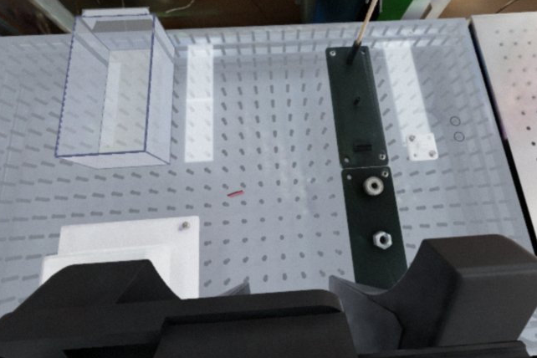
Determine whether the dark rectangular plate at pixel (350, 125) is narrower than 30 mm. Write 1 for yes and 0 for no.
0

Judging by the image, how wide do you think the small white square plate at pixel (413, 144) is? Reply in plain English.
Best guess: 42 mm.

Now find how far the clear container at pixel (115, 122) is from the small white square plate at pixel (413, 144). Reply in plain English.
About 435 mm, straight-line.

How long is the clear container in actual size? Reply in plain English.
It's about 211 mm long.

Could you estimate how far the clear container is from the camera? Reply in plain English.
Roughly 329 mm.

Tell me how far into the scene the small white square plate at pixel (413, 144) sits, measured from the camera. Reply in plain English.
The depth is 329 mm.

